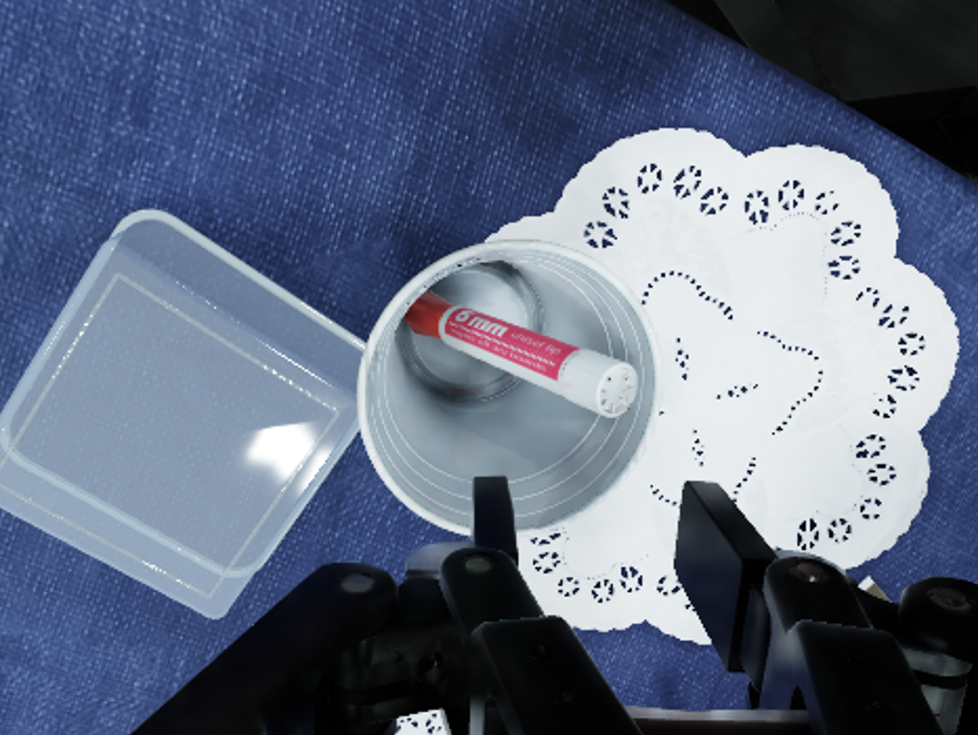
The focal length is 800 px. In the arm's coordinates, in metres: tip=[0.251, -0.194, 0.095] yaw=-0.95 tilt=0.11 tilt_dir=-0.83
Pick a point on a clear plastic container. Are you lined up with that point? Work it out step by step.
Clear plastic container: pixel (152, 349)
Where the gripper would land: (493, 365)
Offset right in the picture ~ -0.128 m
Offset up in the picture ~ 0.005 m
Picture right, in the arm's axes = (cos(yaw), sin(yaw)) = (cos(-0.95), sin(-0.95)) = (0.582, -0.813)
Picture up, in the arm's axes = (-sin(yaw), cos(yaw)) = (0.813, 0.582)
Move = offset right * picture right + offset up * picture up = -0.128 * (0.582, -0.813) + 0.005 * (0.813, 0.582) = (-0.070, 0.107) m
Goal = tip + move = (0.251, -0.194) + (-0.070, 0.107) = (0.181, -0.087) m
Distance to move = sqrt((-0.070)**2 + 0.107**2) = 0.128 m
Lined up (within 0.02 m)? 0.128 >= 0.02, so no
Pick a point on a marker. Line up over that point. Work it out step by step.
Marker: pixel (605, 385)
Where the gripper would land: (493, 365)
Offset right in the picture ~ 0.028 m
Offset up in the picture ~ 0.006 m (measured in the arm's xy plane; from this camera angle, the point appears below the landing spot)
Picture right, in the arm's axes = (cos(yaw), sin(yaw)) = (cos(-0.95), sin(-0.95)) = (0.582, -0.813)
Picture up, in the arm's axes = (-sin(yaw), cos(yaw)) = (0.813, 0.582)
Move = offset right * picture right + offset up * picture up = 0.028 * (0.582, -0.813) + 0.006 * (0.813, 0.582) = (0.021, -0.019) m
Goal = tip + move = (0.251, -0.194) + (0.021, -0.019) = (0.272, -0.213) m
Distance to move = sqrt(0.021**2 + (-0.019)**2) = 0.028 m
Lined up to begin with (within 0.02 m)? 0.028 >= 0.02, so no
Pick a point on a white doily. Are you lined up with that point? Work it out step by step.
White doily: pixel (788, 465)
Where the gripper would land: (493, 365)
Offset right in the picture ~ 0.156 m
Offset up in the picture ~ -0.064 m
Picture right, in the arm's axes = (cos(yaw), sin(yaw)) = (cos(-0.95), sin(-0.95)) = (0.582, -0.813)
Picture up, in the arm's axes = (-sin(yaw), cos(yaw)) = (0.813, 0.582)
Move = offset right * picture right + offset up * picture up = 0.156 * (0.582, -0.813) + (-0.064) * (0.813, 0.582) = (0.039, -0.164) m
Goal = tip + move = (0.251, -0.194) + (0.039, -0.164) = (0.290, -0.358) m
Distance to move = sqrt(0.039**2 + (-0.164)**2) = 0.169 m
Lined up (within 0.02 m)? 0.169 >= 0.02, so no
